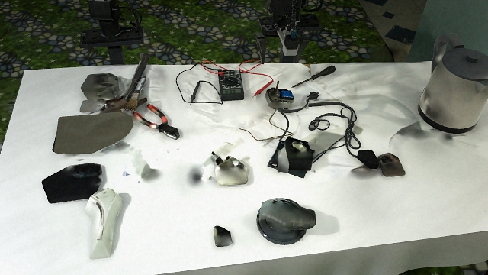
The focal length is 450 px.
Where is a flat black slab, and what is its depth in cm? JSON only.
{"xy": [66, 185], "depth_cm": 110.1}
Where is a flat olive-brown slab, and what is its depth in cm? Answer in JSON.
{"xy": [113, 128], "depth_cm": 122.1}
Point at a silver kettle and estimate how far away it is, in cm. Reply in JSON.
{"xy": [444, 103], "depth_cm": 120.4}
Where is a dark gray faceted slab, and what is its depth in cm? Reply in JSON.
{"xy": [105, 91], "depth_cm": 132.3}
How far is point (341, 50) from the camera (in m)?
2.31
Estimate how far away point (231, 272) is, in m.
0.99
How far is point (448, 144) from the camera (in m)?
1.23
